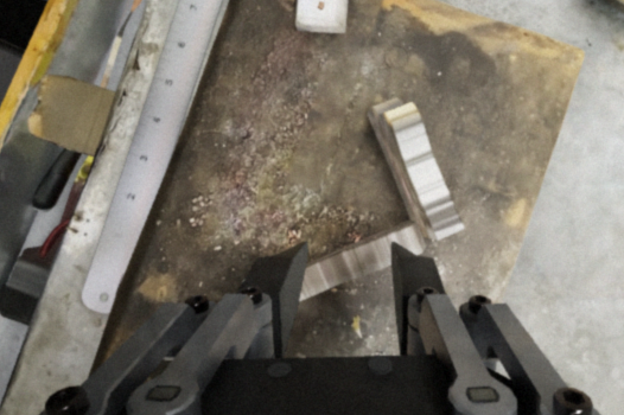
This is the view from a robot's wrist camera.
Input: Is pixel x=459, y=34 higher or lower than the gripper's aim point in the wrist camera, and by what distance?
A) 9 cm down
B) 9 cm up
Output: B
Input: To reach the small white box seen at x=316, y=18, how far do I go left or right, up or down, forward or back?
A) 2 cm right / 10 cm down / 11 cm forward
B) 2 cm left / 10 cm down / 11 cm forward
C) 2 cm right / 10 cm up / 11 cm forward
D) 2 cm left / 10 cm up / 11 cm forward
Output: D
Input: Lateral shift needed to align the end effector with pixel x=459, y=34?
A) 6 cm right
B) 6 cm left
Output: A
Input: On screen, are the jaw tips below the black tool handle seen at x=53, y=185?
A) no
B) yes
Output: B
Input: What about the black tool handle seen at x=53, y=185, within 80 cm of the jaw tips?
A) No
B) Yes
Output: B
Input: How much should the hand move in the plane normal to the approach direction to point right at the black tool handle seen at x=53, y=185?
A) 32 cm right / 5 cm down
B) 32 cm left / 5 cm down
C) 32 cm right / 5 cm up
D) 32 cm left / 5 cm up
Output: B
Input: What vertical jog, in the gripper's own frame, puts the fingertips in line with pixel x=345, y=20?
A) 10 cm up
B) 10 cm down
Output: A
